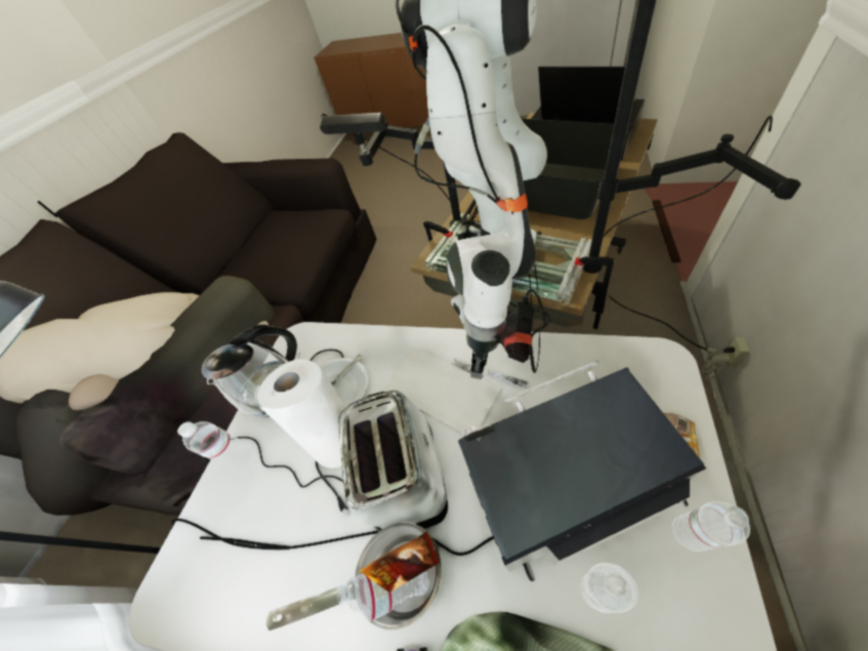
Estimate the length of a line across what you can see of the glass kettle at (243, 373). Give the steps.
Real size ≈ 19.9 cm
Opposite edges: (229, 401), (269, 326)
Apparent size = √((269 − 229)² + (401 − 326)²) = 85 px
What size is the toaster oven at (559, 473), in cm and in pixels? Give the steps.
Real size ≈ 35.1 cm
Opposite edges: (484, 511), (670, 420)
Apparent size = √((670 − 484)² + (511 − 420)²) = 207 px
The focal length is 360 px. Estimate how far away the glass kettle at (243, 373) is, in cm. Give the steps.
Depth = focal length × real size / apparent size = 360 × 19.9 / 85 = 84.3 cm
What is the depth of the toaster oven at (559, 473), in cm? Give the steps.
Depth = focal length × real size / apparent size = 360 × 35.1 / 207 = 61.0 cm
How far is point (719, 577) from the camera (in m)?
0.638
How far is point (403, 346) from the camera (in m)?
1.045
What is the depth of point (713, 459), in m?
0.754
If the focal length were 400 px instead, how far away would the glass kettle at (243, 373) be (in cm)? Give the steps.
Depth = focal length × real size / apparent size = 400 × 19.9 / 85 = 93.6 cm
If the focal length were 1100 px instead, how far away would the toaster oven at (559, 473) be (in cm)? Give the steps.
Depth = focal length × real size / apparent size = 1100 × 35.1 / 207 = 186.5 cm
